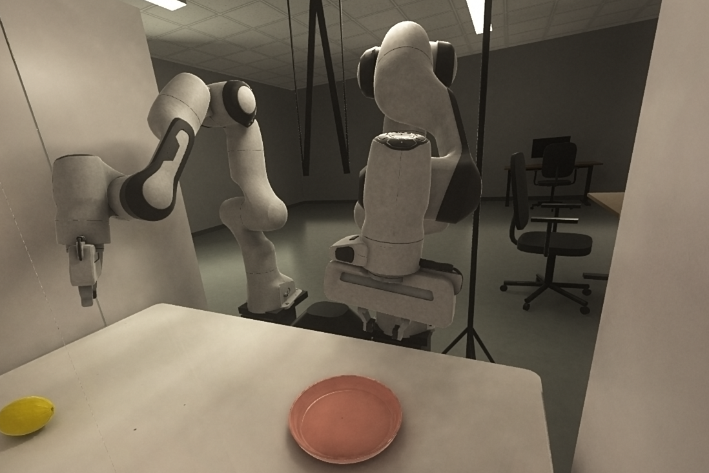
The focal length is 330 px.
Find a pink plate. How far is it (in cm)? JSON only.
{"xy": [355, 435], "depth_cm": 54.5}
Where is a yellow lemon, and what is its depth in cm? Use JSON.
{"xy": [20, 417], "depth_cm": 58.7}
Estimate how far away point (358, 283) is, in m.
0.50
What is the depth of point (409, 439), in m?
0.54
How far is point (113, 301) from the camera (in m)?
1.04
